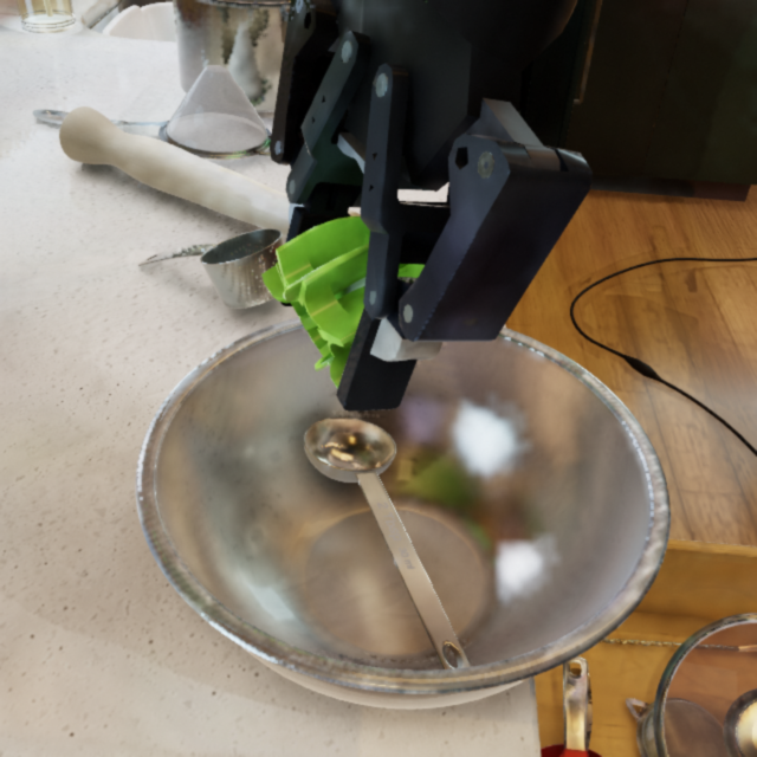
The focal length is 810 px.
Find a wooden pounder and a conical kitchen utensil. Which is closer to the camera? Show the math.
Wooden pounder: at (149, 166), depth ~ 60.8 cm
Conical kitchen utensil: at (219, 101), depth ~ 67.0 cm
Compare the depths: 60.8 < 67.0
Closer: wooden pounder
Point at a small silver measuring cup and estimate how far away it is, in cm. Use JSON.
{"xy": [239, 256], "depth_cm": 53.0}
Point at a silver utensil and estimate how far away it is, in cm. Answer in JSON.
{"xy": [340, 440], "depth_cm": 39.2}
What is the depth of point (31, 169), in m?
0.660
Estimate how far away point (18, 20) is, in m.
0.975
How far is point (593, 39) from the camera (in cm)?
195.9
